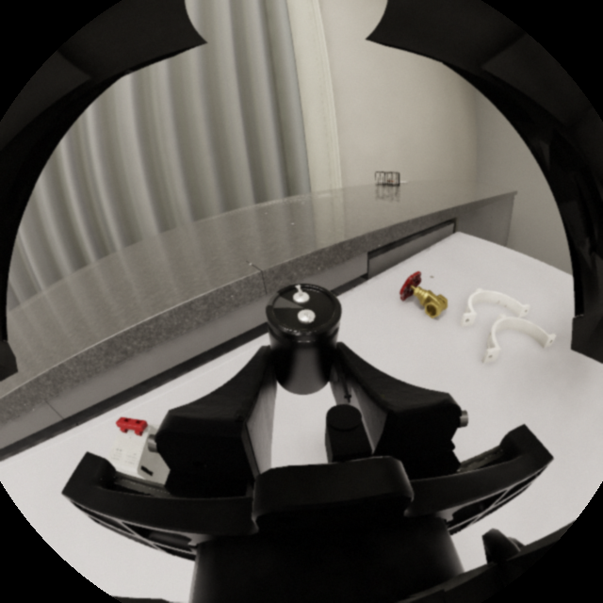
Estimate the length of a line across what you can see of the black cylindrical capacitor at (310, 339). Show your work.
Actual size ≈ 2.5 cm
Opposite edges: (269, 339), (337, 339)
Apparent size = 337 - 269 = 68 px
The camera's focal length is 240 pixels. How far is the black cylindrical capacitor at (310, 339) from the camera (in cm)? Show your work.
Depth = focal length · actual size / apparent size = 240 · 2.5 / 68 = 8.8 cm
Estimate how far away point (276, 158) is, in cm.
76.6
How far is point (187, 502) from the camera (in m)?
0.030
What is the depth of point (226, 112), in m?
0.595
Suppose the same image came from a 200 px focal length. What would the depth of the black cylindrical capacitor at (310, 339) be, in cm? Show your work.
Depth = focal length · actual size / apparent size = 200 · 2.5 / 68 = 7.4 cm
